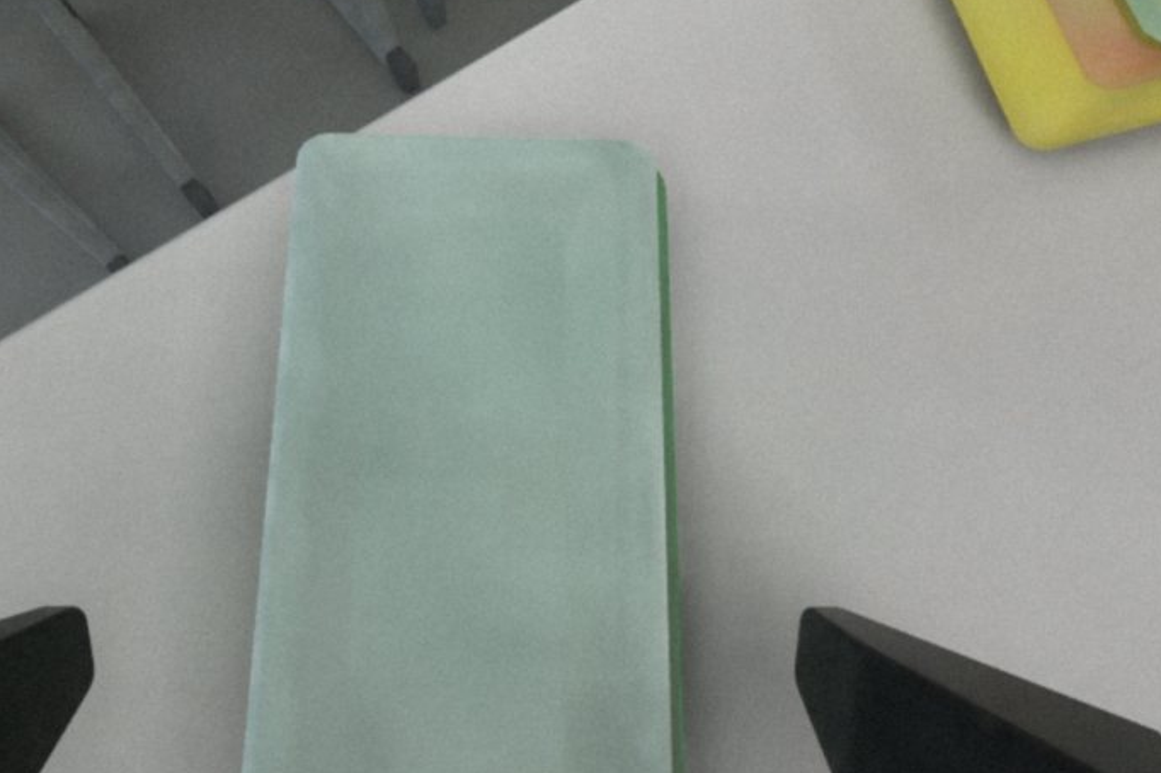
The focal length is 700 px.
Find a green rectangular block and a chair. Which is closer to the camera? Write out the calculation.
Green rectangular block: at (472, 758), depth ≈ 9.8 cm
Chair: at (80, 48), depth ≈ 78.6 cm
Comparison: 9.8 < 78.6
Closer to the camera: green rectangular block
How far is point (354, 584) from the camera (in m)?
0.103
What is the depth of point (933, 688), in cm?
6.0
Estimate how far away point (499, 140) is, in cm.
12.0
